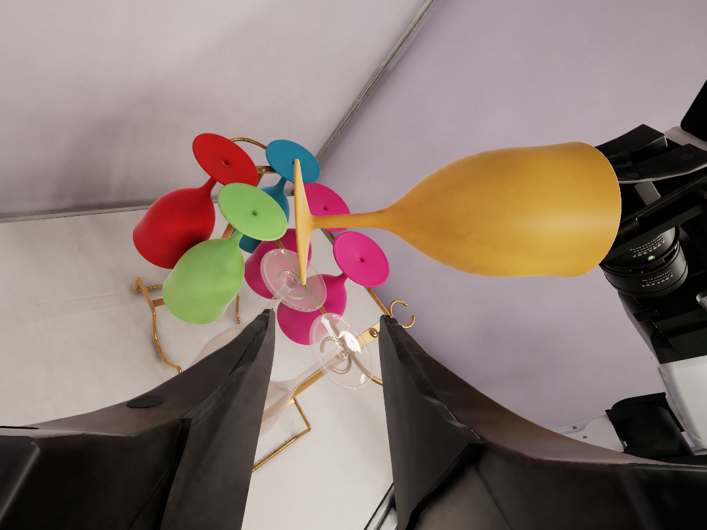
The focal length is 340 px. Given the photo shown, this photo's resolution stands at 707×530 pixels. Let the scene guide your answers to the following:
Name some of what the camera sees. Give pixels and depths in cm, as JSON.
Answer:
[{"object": "red wine glass", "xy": [167, 238], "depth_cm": 38.1}, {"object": "pink wine glass", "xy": [355, 245], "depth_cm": 39.7}, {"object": "green wine glass", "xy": [216, 267], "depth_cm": 35.8}, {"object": "gold wine glass rack", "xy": [153, 312], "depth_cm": 50.2}, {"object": "yellow wine glass", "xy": [567, 199], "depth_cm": 17.9}]

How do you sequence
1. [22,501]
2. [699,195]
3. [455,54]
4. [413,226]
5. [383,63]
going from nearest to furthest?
1. [22,501]
2. [413,226]
3. [699,195]
4. [455,54]
5. [383,63]

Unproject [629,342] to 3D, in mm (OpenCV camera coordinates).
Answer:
(544, 149, 717)

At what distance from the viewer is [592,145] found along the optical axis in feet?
2.202

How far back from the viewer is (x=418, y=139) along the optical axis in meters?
0.848

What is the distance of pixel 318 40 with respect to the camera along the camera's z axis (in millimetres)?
645

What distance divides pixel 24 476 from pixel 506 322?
0.904 meters

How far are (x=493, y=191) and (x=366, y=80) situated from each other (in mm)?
798

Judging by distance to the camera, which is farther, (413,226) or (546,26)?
(546,26)

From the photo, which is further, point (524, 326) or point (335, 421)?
point (524, 326)

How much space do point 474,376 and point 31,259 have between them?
95.3cm

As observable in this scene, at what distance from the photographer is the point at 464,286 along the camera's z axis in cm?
87.1

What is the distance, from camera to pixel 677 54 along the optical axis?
0.585 meters

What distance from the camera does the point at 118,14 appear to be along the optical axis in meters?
0.405

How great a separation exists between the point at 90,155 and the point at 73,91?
12.1 centimetres

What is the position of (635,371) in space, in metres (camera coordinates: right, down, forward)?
(0.559, 0.209, 0.724)

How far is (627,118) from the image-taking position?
63.7cm

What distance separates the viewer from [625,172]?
237 mm
